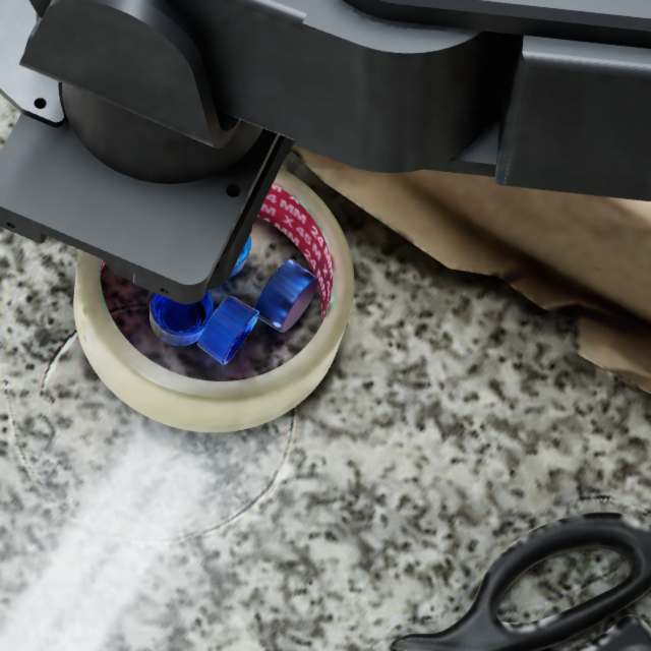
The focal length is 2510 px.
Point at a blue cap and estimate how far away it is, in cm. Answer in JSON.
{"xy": [223, 346], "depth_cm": 79.5}
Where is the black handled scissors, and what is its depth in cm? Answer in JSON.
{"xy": [468, 630], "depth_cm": 77.5}
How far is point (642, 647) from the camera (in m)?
0.780
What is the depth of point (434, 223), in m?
0.819
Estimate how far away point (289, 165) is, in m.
0.841
